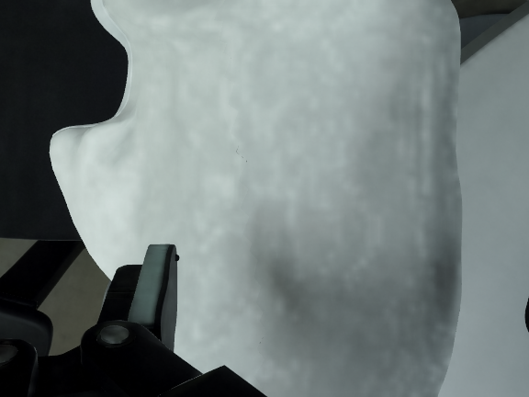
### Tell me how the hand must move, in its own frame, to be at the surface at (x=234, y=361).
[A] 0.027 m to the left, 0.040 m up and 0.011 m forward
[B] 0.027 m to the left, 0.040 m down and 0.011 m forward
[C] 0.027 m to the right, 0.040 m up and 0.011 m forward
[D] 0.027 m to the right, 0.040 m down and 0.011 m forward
B

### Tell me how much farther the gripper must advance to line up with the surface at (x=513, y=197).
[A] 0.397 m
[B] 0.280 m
B

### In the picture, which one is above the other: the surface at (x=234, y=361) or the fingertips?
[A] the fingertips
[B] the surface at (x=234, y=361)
A

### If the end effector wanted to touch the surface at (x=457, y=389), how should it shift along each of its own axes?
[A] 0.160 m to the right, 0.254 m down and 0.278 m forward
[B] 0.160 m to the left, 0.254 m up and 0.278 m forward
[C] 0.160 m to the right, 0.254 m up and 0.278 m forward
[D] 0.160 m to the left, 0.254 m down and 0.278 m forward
A

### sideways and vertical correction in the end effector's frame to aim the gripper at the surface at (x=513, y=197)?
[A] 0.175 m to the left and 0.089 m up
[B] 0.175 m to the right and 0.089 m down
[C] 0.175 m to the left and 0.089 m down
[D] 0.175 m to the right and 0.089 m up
B

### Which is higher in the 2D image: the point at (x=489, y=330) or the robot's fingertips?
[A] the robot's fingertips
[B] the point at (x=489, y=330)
A

